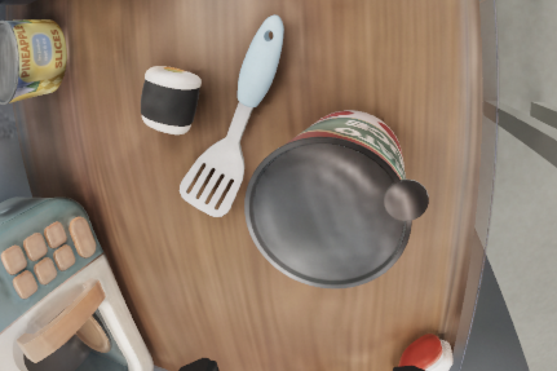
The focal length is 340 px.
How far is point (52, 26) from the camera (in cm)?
20.0
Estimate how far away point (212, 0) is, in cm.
18.3
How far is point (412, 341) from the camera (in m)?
0.222
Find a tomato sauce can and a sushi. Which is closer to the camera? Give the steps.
Tomato sauce can: at (309, 203), depth ≈ 12.6 cm
Sushi: at (175, 92), depth ≈ 17.0 cm
Comparison: 12.6 < 17.0
Closer to the camera: tomato sauce can
